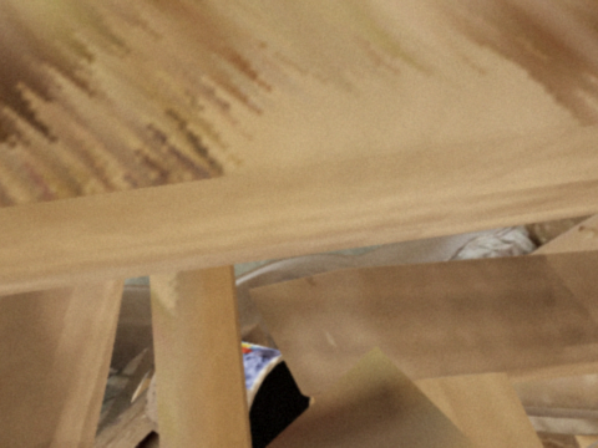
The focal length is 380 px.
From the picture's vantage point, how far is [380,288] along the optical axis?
4.72 inches

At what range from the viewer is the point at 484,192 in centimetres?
7.0

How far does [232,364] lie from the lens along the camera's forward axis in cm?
11.7

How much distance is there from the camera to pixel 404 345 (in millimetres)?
115

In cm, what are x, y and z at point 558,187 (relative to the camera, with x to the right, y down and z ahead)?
(5.4, -0.8, 7.4)

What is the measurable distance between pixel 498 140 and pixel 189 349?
10.3 cm

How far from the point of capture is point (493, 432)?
99mm

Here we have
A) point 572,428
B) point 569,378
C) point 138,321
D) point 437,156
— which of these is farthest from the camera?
point 138,321

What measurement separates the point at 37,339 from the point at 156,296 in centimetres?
3.4

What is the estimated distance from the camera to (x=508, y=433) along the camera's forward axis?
99 millimetres

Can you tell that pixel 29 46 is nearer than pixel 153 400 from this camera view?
Yes

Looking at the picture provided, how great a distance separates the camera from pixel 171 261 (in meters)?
0.10

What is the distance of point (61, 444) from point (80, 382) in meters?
0.02

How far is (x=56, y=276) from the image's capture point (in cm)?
9.6

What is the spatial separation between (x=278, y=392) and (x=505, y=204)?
0.32 meters

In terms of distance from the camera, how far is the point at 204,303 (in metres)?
0.12

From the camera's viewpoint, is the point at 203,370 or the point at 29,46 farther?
the point at 203,370

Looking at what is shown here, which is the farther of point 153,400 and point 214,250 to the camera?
point 153,400

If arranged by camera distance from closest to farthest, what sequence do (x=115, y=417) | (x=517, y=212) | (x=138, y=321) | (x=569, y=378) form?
(x=517, y=212), (x=569, y=378), (x=115, y=417), (x=138, y=321)

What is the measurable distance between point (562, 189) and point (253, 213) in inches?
2.61

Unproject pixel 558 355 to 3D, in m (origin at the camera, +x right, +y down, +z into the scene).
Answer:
(0.083, 0.042, 0.114)

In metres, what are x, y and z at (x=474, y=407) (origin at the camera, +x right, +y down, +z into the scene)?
(0.049, 0.052, 0.103)
